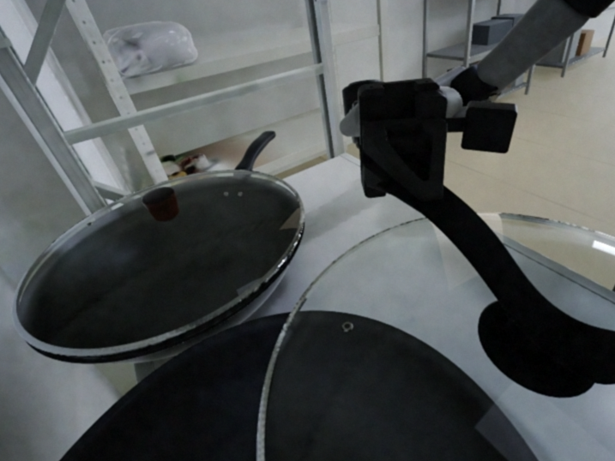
> Which one is deeper in the image, the spot at pixel column 505, row 349 or the glass lid located at column 88, row 282?
The glass lid located at column 88, row 282.
> Which of these is closer to the viewer: the spot at pixel column 227, row 345 or the spot at pixel column 523, row 287?
The spot at pixel column 523, row 287.
> Give me the range from the camera to the spot at pixel column 149, row 422.
30.4cm.
> is the spot at pixel column 497, row 79 further away than 20cm from cam
True or false?
True.
> Going by depth from the camera, is the spot at pixel column 145, row 405 the nearer one relative to the spot at pixel column 484, row 178? True or false?
True.
> Calculate the distance from the glass lid located at column 88, row 282 to the spot at pixel column 145, row 405.
14.5cm.
> Judging from the image, how far is the spot at pixel column 505, row 349 from the spot at pixel column 497, row 79?
51.0cm.
